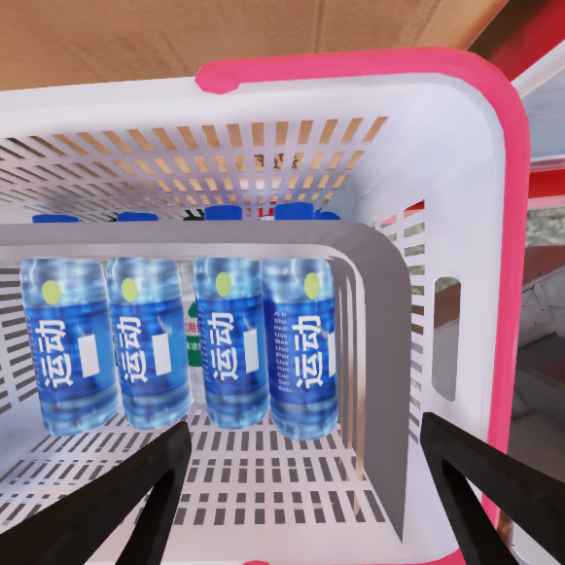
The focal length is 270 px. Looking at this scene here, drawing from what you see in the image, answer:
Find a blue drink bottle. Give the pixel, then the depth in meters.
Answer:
[306, 328], 0.233 meters

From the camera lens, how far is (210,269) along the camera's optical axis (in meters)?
0.245

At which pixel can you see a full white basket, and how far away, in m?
(452, 143), 0.154 m

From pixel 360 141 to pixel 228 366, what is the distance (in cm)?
20.9

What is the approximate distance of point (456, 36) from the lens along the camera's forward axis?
20.9 centimetres

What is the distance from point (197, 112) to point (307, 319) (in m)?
0.162

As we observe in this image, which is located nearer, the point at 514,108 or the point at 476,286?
the point at 514,108

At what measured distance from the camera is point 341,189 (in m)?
0.241

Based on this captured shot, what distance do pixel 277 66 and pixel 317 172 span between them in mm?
92

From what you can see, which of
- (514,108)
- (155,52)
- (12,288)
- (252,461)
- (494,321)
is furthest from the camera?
(12,288)

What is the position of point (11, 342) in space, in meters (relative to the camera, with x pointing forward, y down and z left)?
(0.281, 0.064, 0.281)

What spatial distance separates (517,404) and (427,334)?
63.3 cm

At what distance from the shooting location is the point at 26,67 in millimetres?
216

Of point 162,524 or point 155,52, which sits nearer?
point 162,524

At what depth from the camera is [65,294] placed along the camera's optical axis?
254 mm

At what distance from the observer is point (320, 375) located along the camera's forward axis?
241mm

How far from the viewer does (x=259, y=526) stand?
0.632 feet

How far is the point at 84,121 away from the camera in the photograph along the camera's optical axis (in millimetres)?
153

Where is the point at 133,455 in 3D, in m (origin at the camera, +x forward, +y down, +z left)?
(0.078, 0.051, 0.043)
